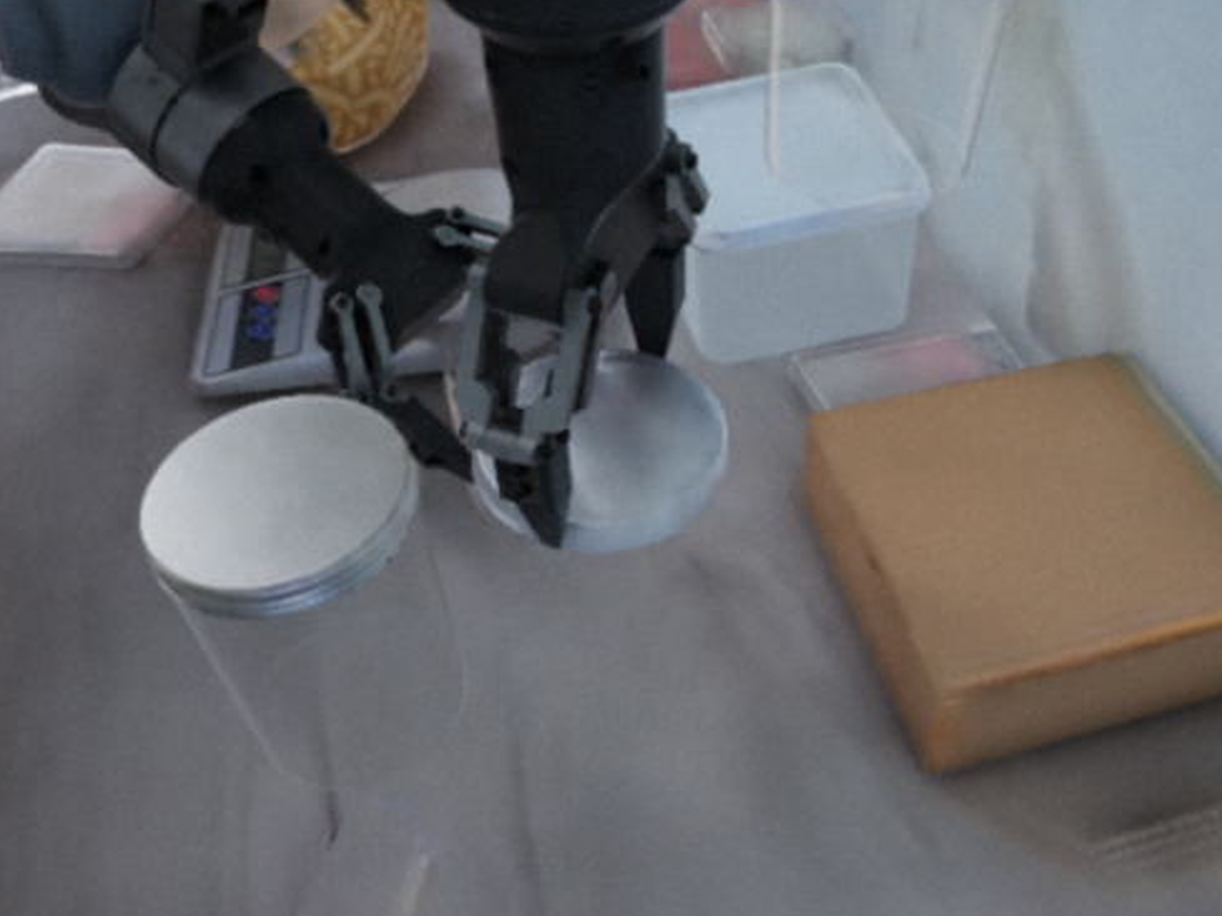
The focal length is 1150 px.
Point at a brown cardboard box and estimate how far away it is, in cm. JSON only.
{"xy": [977, 560], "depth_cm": 46.7}
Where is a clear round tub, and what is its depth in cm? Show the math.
Position in the image: (846, 129)
Edges: (765, 97), (985, 97)
Size in pixels = 985 − 765 = 220 px
Physical size ≈ 10.1 cm
Distance from the camera = focal length × physical size / size in pixels = 1150 × 10.1 / 220 = 52.8 cm
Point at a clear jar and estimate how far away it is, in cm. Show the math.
Position in the image: (402, 691)
Edges: (237, 705), (454, 630)
Size in pixels = √((454 − 237)² + (705 − 630)²) = 230 px
Physical size ≈ 8.5 cm
Distance from the camera = focal length × physical size / size in pixels = 1150 × 8.5 / 230 = 42.5 cm
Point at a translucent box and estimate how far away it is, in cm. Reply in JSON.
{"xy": [836, 294], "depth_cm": 60.0}
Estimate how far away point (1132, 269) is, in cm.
53.4
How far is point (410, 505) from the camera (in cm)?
39.5
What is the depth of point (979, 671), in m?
0.434
